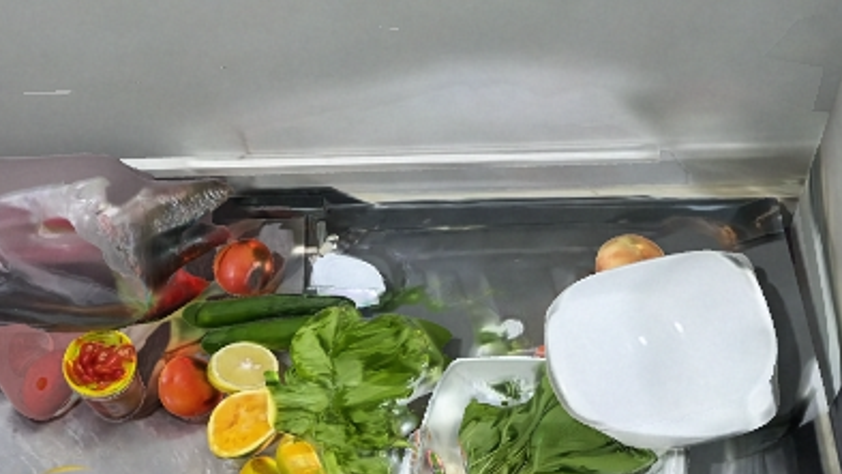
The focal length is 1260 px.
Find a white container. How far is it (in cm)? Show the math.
Location: (622, 369)
Edge pixels: (548, 377), (775, 331)
Apparent size = sqrt((775 - 548)**2 + (377 - 331)**2) = 232 px
True size ~ 24.8 cm
Distance from the camera = focal length * true size / apparent size = 1260 * 24.8 / 232 = 134.7 cm
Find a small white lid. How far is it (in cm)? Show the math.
Location: (341, 279)
Edge pixels: (313, 265), (383, 292)
Apparent size = sqrt((383 - 313)**2 + (292 - 265)**2) = 75 px
True size ~ 9.0 cm
Distance from the camera = focal length * true size / apparent size = 1260 * 9.0 / 75 = 151.2 cm
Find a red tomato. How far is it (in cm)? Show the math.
Location: (181, 380)
Edge pixels: (173, 358), (201, 417)
Apparent size = sqrt((201 - 173)**2 + (417 - 358)**2) = 65 px
True size ~ 7.0 cm
Distance from the camera = focal length * true size / apparent size = 1260 * 7.0 / 65 = 135.7 cm
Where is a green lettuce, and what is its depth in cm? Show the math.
Location: (346, 352)
Edge pixels: (263, 376), (415, 427)
Apparent size = sqrt((415 - 263)**2 + (427 - 376)**2) = 160 px
True size ~ 17.3 cm
Distance from the camera = focal length * true size / apparent size = 1260 * 17.3 / 160 = 136.2 cm
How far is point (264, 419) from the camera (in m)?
1.316
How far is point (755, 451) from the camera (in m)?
1.385
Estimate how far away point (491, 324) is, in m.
1.460
